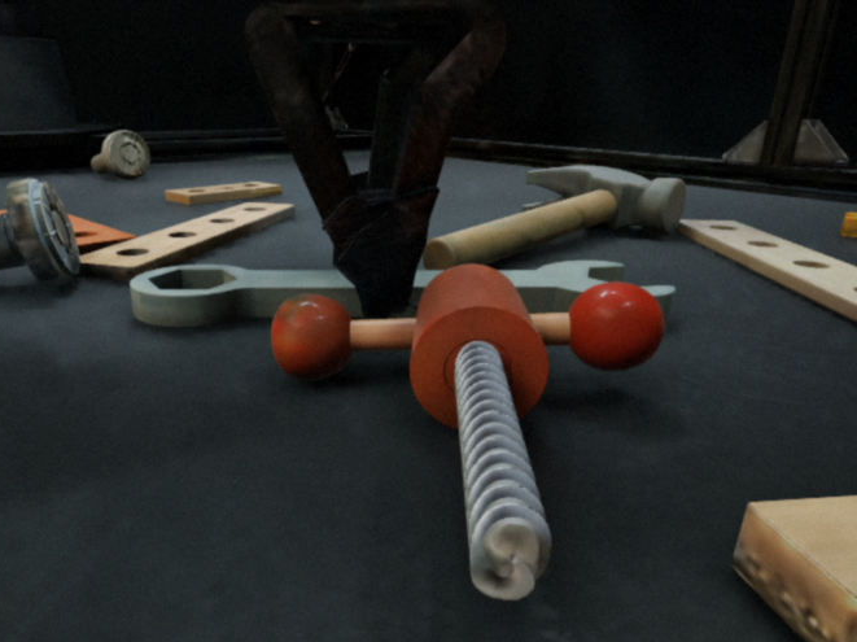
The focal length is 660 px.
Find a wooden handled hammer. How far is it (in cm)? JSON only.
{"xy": [632, 197], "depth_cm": 31.7}
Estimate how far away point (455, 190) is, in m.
0.474
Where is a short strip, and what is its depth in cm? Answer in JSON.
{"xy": [195, 193], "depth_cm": 39.9}
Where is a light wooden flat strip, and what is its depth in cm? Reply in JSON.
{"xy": [822, 270], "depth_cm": 23.5}
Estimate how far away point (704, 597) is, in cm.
9.0
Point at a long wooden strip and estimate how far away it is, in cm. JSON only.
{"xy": [164, 241], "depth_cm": 27.3}
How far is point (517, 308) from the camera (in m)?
0.129
